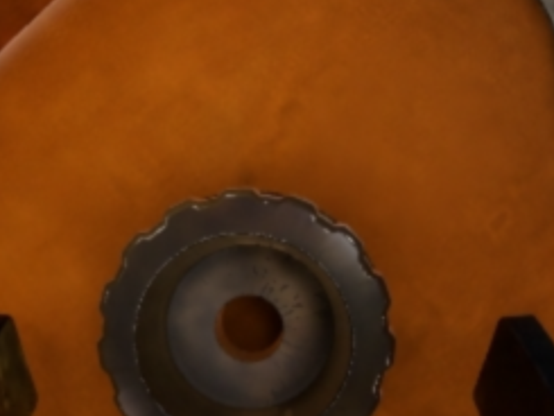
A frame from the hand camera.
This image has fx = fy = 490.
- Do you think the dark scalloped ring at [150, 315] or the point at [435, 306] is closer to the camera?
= dark scalloped ring at [150, 315]
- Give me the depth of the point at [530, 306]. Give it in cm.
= 12.0
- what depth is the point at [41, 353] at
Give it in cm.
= 11.9
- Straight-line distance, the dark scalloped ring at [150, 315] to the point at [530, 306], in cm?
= 9.9
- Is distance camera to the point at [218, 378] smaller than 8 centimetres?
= no
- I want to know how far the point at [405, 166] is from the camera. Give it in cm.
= 12.2
